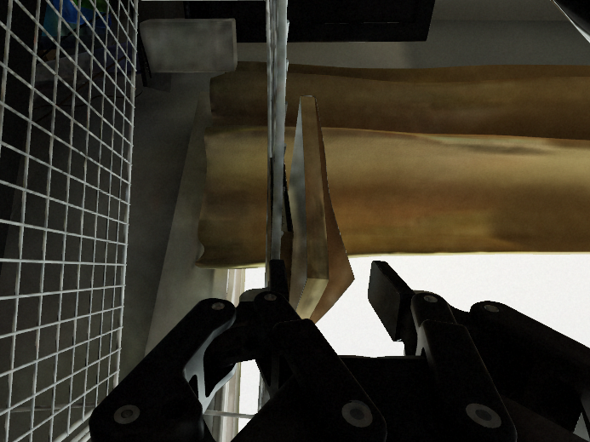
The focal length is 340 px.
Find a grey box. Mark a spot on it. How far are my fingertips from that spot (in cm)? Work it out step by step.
Where the fingertips would meet: at (325, 278), depth: about 16.9 cm
Grey box: at (158, 35), depth: about 73.7 cm
Ahead = object depth - fingertip depth = 73.7 - 16.9 = 56.8 cm
Right of the fingertips: about -26.3 cm
Down from the fingertips: about -47.0 cm
Straight-line distance = sqrt(ahead^2 + right^2 + down^2) = sqrt(56.8^2 + (-26.3)^2 + (-47.0)^2) = 78.3 cm
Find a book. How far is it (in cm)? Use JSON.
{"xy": [323, 238], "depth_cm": 17.2}
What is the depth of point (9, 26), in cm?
23.7
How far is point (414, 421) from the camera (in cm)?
7.3
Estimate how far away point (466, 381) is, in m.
0.076
